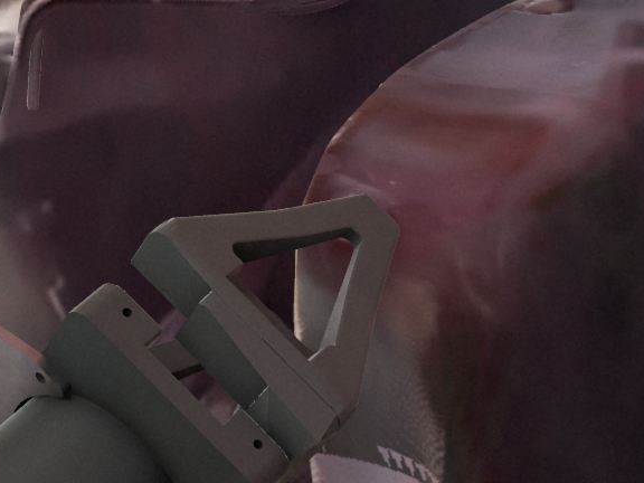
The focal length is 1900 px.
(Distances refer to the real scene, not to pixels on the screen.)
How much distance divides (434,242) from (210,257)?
4.56 inches

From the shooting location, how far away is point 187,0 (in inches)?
26.80

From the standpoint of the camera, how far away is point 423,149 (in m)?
0.615

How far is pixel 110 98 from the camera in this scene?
0.642 m

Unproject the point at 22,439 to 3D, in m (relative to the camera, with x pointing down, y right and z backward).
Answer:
(0.049, -0.074, -0.467)

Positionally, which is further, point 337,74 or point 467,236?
point 337,74

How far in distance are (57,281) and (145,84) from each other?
75 mm

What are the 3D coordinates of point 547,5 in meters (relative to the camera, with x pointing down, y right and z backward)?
(-0.099, 0.095, -0.802)

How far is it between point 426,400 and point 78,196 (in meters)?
0.163

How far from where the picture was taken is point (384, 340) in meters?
0.549

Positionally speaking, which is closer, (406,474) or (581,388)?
(406,474)

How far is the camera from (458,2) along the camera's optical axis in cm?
85.1

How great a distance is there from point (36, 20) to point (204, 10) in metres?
0.105

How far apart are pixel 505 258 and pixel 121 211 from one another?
0.512 ft

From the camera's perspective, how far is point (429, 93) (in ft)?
2.197

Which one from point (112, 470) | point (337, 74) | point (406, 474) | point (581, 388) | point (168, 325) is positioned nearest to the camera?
point (112, 470)

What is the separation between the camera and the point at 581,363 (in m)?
0.601

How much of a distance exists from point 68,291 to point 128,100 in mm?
69

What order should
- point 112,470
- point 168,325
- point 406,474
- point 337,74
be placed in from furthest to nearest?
point 337,74 > point 168,325 > point 406,474 > point 112,470

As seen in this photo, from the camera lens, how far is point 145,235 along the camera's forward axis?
693 millimetres

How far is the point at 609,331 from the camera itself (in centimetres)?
62.3

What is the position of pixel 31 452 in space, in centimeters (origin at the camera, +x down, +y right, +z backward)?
(5.1, -7.1, -46.3)
